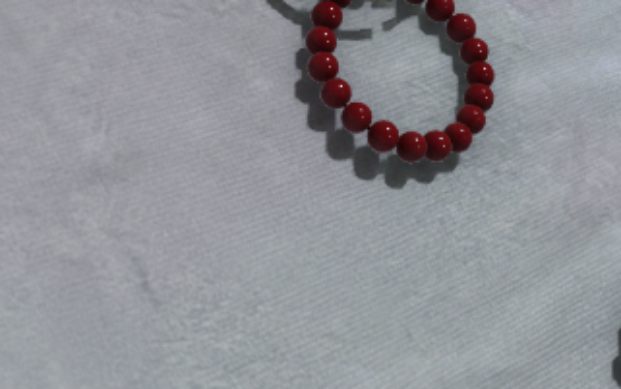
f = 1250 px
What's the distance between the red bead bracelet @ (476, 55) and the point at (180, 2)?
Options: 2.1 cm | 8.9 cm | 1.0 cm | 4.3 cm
8.9 cm
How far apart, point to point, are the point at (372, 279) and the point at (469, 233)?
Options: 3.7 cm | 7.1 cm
3.7 cm
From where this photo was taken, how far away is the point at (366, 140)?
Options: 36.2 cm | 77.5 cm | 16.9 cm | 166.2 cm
36.2 cm
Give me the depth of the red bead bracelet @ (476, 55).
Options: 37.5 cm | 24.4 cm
37.5 cm
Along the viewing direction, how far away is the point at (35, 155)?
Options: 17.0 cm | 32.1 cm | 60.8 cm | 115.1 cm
32.1 cm
